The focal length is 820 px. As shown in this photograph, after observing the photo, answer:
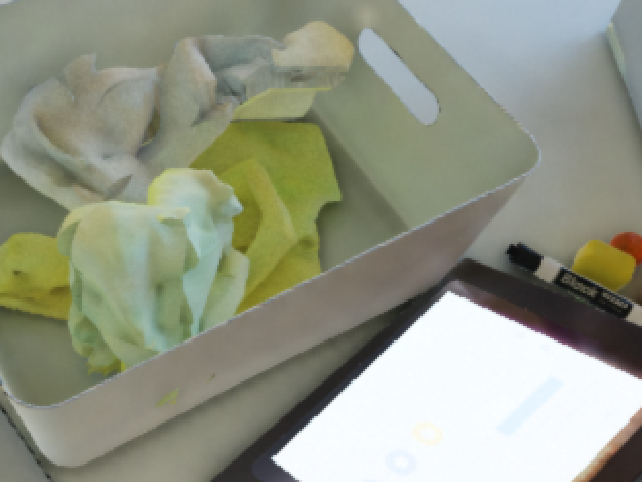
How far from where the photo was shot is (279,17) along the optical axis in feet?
2.43

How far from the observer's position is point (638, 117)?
2.774 ft

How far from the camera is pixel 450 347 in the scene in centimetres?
62.2

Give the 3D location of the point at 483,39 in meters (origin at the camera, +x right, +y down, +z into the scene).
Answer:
(0.161, -0.206, 0.873)

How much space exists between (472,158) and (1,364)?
37.9 cm

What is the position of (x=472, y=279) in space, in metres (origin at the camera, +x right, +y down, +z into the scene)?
(0.117, 0.031, 0.682)

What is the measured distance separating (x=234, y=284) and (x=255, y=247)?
0.05 m

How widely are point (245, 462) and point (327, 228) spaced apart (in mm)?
225

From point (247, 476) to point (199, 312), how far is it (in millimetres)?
117

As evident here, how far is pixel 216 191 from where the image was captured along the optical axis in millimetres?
552

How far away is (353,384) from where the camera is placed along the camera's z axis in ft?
1.98

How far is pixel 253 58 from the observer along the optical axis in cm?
63.8

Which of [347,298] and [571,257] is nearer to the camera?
[347,298]

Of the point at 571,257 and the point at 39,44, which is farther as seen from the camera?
the point at 571,257

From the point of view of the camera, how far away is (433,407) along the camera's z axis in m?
0.58

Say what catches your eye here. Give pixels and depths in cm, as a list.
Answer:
- grey cloth (130, 119): 60.3 cm
- black tablet (513, 419): 56.2 cm
- pale green cloth (183, 230): 49.2 cm

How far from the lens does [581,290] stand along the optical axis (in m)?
0.71
